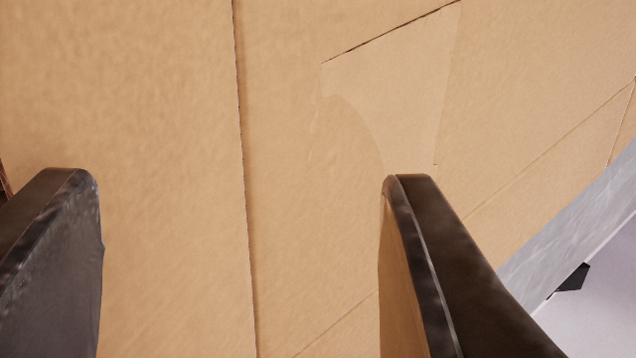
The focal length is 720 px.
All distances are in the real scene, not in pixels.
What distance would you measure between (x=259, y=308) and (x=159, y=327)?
0.050 meters

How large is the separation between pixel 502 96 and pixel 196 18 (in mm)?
150

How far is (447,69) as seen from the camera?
21.3cm

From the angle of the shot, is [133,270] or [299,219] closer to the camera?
[133,270]

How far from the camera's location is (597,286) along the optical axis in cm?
53.8

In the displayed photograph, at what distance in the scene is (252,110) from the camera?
0.523 feet

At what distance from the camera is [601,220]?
1.538 ft

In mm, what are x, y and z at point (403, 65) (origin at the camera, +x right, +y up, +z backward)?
(23, 31, -195)

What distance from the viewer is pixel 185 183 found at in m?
0.146

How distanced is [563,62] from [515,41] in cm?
5.0

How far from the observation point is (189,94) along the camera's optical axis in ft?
0.449

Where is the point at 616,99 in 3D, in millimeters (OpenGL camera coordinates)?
(146, 39, -353)

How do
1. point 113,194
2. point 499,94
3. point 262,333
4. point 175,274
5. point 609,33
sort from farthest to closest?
point 609,33, point 499,94, point 262,333, point 175,274, point 113,194

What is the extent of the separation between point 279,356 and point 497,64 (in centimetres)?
11.7

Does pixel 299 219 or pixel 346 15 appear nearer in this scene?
pixel 346 15

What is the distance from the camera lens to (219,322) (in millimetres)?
182

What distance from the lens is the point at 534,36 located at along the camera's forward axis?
24.8 centimetres
